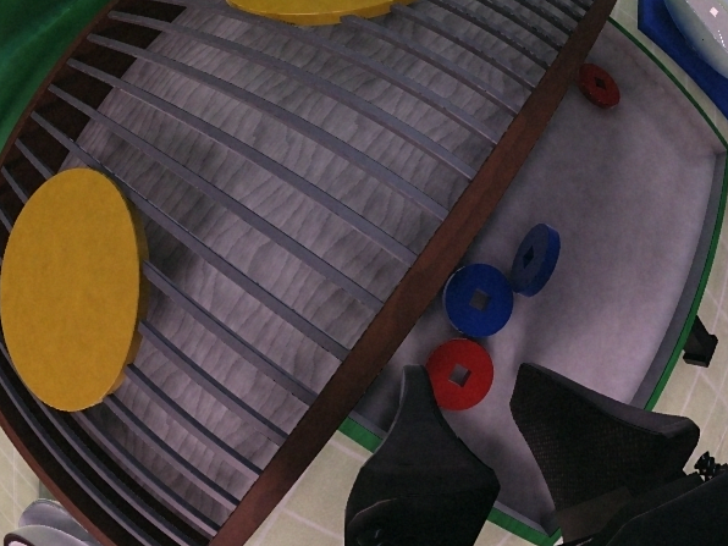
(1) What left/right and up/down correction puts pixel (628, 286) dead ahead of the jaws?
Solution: Right by 4 in, then up by 1 in
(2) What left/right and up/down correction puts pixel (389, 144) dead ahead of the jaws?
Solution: Left by 1 in, then up by 3 in
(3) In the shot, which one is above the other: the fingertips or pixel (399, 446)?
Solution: The fingertips
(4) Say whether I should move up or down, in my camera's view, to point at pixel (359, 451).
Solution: Down
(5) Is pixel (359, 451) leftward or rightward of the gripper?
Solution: Left
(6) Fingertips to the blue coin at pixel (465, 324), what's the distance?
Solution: 1 in
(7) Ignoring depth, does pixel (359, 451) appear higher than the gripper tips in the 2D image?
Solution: No
